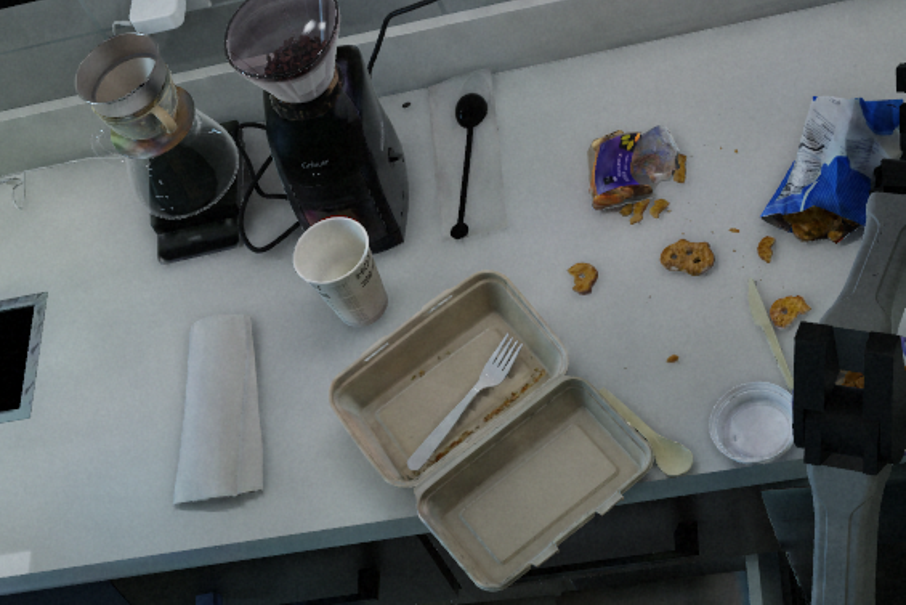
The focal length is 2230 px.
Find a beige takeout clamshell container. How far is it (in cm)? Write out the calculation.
Position in the image: (515, 517)
Edges: (401, 325), (575, 531)
Apparent size = √((575 - 401)² + (531 - 325)²) = 270 px
Actual size ≈ 30.4 cm
Distance = focal length · actual size / apparent size = 2230 · 30.4 / 270 = 251.1 cm
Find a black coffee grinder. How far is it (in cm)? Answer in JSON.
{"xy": [300, 154], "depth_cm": 247.9}
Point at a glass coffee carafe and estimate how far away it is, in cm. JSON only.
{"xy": [207, 164], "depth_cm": 266.9}
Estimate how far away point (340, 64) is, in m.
2.491
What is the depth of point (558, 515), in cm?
230.5
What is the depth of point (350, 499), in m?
2.415
